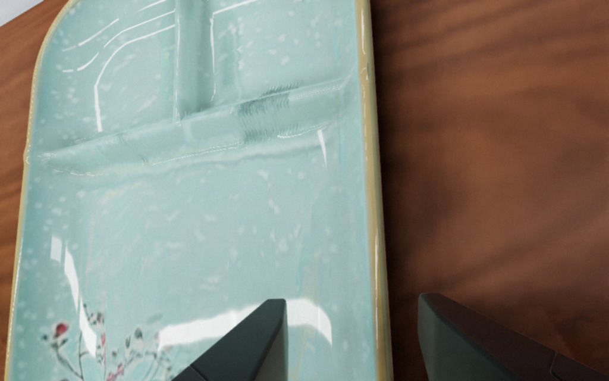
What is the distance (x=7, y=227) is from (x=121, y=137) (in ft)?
0.289

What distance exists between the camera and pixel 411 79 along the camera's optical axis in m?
0.151

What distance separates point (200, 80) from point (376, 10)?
6.3cm

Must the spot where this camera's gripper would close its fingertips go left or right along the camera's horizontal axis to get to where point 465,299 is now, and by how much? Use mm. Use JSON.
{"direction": "right", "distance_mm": 32}

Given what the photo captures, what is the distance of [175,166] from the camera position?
0.175 metres

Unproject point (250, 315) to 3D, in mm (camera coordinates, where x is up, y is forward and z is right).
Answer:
(-24, 96, -10)

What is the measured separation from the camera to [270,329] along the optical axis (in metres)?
0.088

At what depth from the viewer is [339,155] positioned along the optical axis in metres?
0.145

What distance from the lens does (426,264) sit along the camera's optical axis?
0.456ft

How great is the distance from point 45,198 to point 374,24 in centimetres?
13.3

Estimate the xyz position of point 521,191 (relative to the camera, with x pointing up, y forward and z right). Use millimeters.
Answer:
(0, 132, 56)

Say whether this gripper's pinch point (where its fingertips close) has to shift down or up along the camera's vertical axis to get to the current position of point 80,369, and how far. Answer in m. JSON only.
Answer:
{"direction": "down", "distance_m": 0.034}

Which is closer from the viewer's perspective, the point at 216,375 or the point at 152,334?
the point at 216,375

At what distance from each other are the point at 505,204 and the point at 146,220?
0.381 feet

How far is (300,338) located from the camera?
14.3 cm

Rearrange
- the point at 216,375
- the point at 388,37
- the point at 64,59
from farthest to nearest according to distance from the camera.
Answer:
the point at 64,59, the point at 388,37, the point at 216,375

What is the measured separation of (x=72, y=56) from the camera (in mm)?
202

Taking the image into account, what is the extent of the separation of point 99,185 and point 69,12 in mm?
69

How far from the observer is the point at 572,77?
5.16 inches

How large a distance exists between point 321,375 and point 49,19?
8.07 inches

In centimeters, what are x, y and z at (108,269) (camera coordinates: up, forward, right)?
(-2.8, 18.1, -7.0)

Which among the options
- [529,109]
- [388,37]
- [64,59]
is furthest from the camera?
[64,59]

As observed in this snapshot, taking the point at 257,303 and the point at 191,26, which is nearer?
the point at 257,303

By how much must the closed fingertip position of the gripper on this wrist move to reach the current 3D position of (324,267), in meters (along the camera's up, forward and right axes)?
(0.006, 0.033, -0.005)

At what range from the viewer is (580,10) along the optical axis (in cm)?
13.3

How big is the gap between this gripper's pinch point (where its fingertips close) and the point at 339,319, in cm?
2.8

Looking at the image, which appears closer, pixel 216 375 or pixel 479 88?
pixel 216 375
